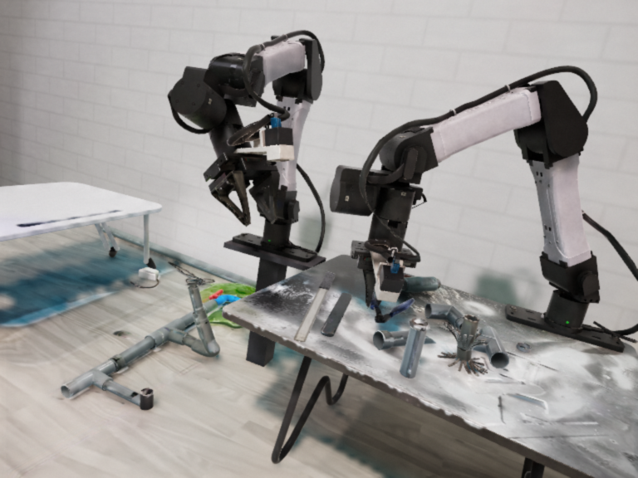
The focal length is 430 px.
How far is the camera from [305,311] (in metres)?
0.706

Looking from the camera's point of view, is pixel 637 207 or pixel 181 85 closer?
pixel 181 85

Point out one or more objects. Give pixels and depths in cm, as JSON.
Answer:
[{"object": "white lap table", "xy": [88, 202], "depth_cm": 122.5}, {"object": "fringed grey pipe", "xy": [462, 337], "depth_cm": 60.1}, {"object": "blue handled cutting pliers", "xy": [374, 306], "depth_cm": 69.9}, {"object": "grey hacksaw blade", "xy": [322, 290], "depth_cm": 79.8}]

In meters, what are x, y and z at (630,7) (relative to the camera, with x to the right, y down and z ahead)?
(0.673, -0.502, 0.921)

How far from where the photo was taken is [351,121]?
1259mm

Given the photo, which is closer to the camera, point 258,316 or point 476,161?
point 258,316

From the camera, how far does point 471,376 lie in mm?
593

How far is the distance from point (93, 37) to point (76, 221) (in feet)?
3.538

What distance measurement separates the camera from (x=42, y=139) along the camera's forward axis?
78.25 inches

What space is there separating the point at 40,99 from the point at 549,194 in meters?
2.148

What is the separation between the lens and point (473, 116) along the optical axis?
25.04 inches

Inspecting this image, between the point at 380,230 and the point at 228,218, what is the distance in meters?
0.973

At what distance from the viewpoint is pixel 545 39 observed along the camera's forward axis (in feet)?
3.287

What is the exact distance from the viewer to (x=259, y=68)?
27.10 inches

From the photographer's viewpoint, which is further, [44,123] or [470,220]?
[44,123]

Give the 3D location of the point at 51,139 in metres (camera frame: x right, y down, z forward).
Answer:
(-1.227, -0.460, 1.954)

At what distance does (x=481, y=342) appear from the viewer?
0.600 metres

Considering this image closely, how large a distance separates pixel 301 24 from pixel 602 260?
3.444ft
